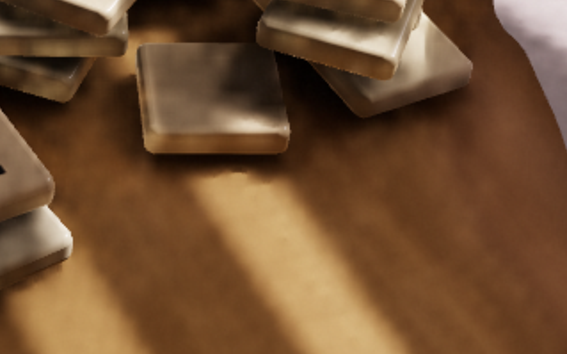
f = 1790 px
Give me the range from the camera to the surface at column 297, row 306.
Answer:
21.4 cm
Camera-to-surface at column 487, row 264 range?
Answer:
22.4 cm
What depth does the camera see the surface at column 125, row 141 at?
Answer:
23.2 cm
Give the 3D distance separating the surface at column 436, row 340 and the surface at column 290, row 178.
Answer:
3.1 cm
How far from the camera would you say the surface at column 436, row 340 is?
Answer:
21.3 cm
